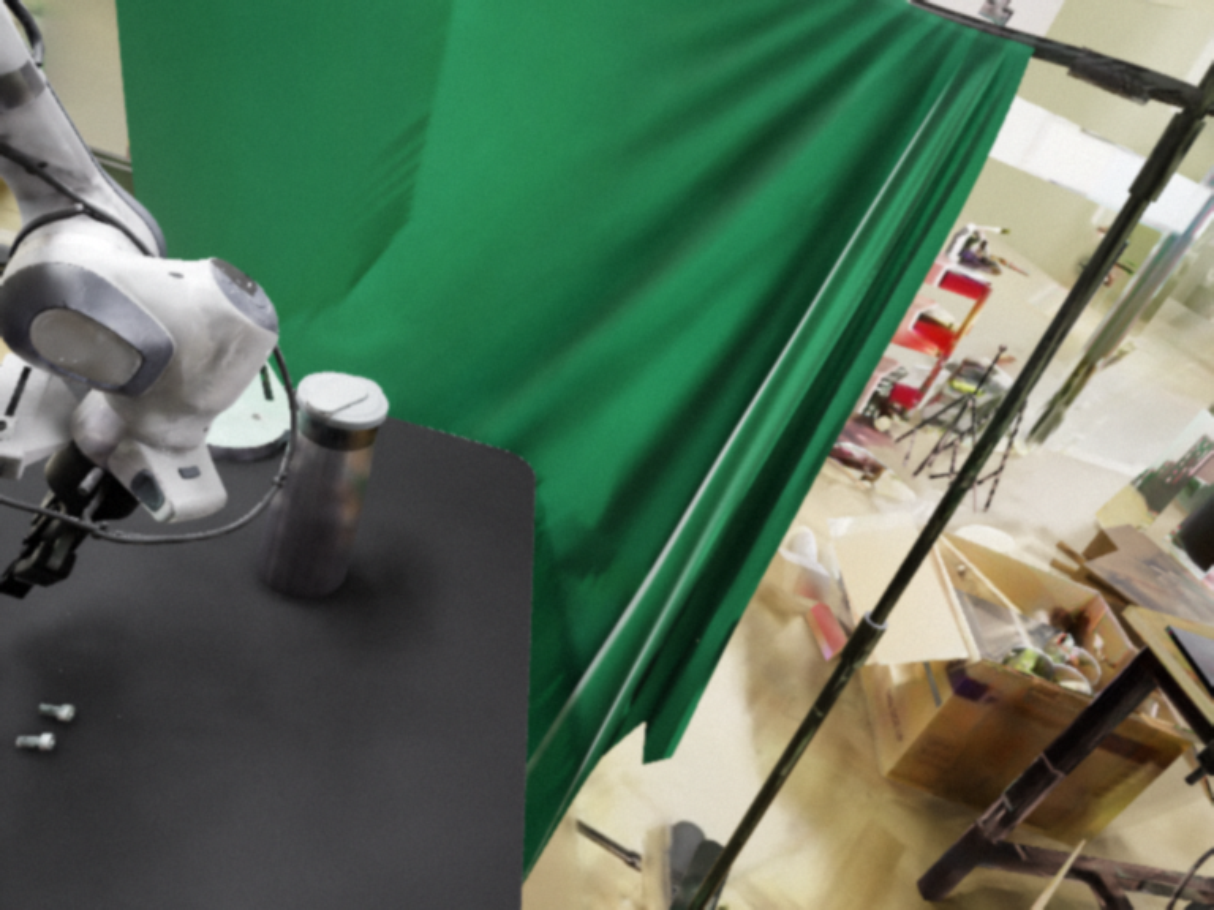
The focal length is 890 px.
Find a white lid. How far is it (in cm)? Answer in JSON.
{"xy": [313, 394], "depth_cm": 84.5}
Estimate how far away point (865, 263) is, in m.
0.987
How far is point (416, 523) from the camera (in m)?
1.125
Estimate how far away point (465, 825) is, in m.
0.800
